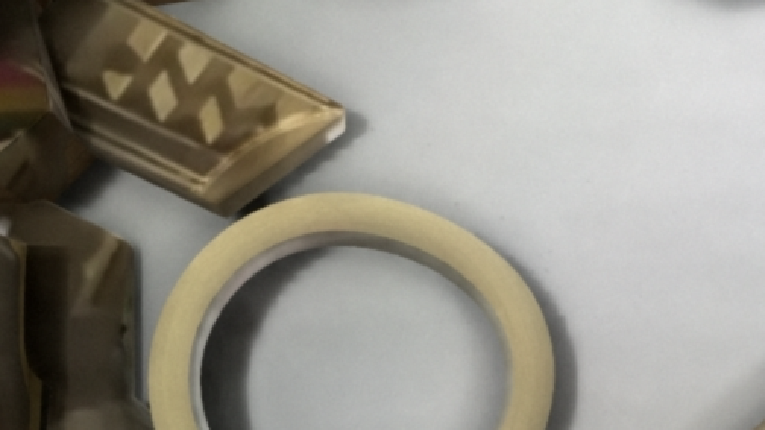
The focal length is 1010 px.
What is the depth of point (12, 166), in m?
0.244
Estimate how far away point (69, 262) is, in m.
0.262
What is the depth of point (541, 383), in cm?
25.3
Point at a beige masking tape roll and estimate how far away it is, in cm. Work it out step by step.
Position in the image: (324, 218)
Edges: (148, 379), (554, 379)
Size in pixels = 554 - 148 = 406 px
Real size: about 10.1 cm
Distance from the camera = focal length * real size / size in pixels = 1010 * 10.1 / 406 = 25.1 cm
